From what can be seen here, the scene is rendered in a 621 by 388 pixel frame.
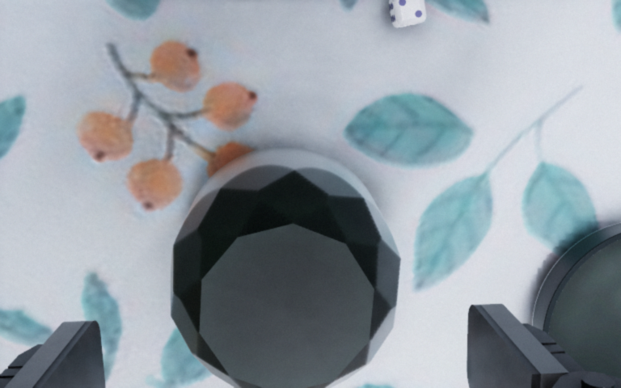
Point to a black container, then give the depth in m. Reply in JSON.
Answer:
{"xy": [285, 268], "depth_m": 0.170}

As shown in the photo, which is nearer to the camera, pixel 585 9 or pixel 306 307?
pixel 306 307

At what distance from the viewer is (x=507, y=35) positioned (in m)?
0.226

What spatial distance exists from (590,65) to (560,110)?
1.9cm

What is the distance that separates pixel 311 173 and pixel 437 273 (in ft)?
0.271

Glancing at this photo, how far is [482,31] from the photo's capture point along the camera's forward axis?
8.87 inches

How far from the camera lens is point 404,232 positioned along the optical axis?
0.238m

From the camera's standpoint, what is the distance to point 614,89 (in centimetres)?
23.2

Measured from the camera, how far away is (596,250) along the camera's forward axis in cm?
22.7

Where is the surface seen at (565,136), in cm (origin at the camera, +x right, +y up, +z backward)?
(9.7, 2.2, -23.5)

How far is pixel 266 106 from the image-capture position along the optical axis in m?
0.226

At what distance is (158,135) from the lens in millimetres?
227

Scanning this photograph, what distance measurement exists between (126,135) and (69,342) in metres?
0.114

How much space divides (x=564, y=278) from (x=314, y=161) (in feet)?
0.341

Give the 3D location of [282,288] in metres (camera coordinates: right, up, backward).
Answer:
(-0.008, -0.026, -0.171)

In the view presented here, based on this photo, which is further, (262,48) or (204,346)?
(262,48)

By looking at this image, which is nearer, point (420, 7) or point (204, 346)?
point (204, 346)

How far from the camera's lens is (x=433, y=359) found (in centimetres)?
24.9
